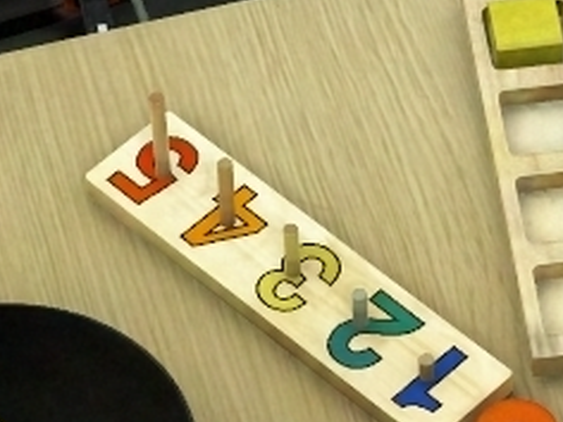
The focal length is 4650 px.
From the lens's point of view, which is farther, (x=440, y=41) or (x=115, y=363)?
(x=440, y=41)

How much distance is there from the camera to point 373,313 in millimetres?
2043

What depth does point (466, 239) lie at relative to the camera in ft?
6.83

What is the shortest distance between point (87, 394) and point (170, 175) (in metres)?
0.13

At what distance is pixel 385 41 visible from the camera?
2.16 meters

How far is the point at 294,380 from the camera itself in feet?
6.69

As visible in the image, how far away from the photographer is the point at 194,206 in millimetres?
2084

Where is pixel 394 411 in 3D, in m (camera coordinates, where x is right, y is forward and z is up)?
(0.049, 2.011, -0.087)

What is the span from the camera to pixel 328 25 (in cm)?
216.3

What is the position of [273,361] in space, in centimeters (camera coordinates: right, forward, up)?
(-0.4, 204.5, -6.6)

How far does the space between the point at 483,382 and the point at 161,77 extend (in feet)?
0.78

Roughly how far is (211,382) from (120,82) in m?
0.18

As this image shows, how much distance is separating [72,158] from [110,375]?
6.24 inches

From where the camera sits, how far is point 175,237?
6.804ft

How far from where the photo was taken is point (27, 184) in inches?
83.13

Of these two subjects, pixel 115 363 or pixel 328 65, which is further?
pixel 328 65
